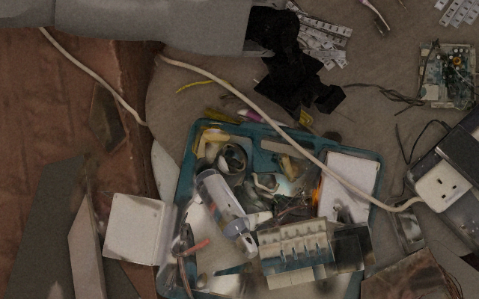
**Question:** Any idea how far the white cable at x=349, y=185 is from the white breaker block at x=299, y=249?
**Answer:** ~14 centimeters

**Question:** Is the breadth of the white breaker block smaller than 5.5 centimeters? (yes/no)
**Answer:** No

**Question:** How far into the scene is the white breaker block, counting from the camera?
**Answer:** ~129 centimeters

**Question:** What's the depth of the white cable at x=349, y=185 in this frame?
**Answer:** ~133 centimeters

